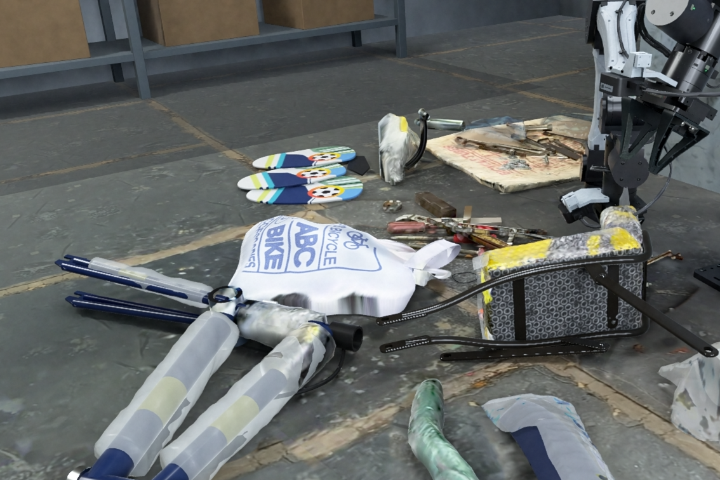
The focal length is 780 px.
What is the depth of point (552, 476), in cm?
80.3
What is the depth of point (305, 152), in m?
2.077
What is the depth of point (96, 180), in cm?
197.2
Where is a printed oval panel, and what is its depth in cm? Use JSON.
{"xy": [313, 176], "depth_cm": 187.8}
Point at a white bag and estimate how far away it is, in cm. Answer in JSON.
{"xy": [280, 262], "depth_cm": 127.3}
